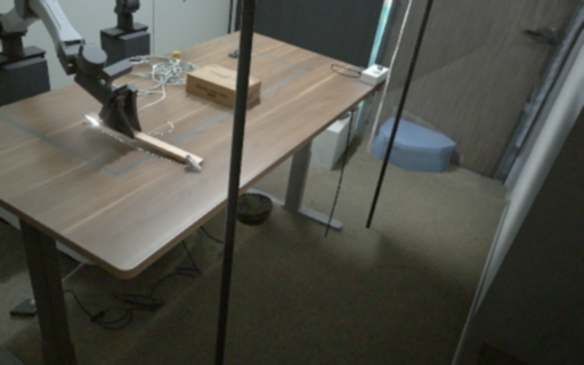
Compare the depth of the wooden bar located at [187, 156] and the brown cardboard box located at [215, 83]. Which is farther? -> brown cardboard box
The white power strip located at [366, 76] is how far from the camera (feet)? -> 6.3
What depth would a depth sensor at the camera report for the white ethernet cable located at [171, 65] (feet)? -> 5.7
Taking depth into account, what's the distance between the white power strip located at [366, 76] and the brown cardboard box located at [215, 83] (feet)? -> 2.2
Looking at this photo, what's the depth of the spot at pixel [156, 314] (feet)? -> 6.3
